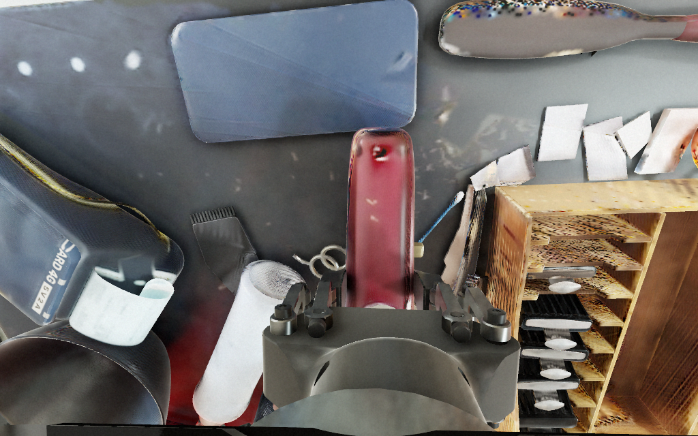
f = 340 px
State the lateral offset of the small white packet located at (x=678, y=139) with respect to the gripper tips. -> 20.4 cm right to line up with the small white packet located at (x=678, y=139).
What is the remaining forward travel for the fingers to reach the small white packet located at (x=678, y=139)? -> Approx. 1.9 cm.
Gripper-frame vertical error to the small white packet located at (x=678, y=139)? -> 9.3 cm up in the tool frame.
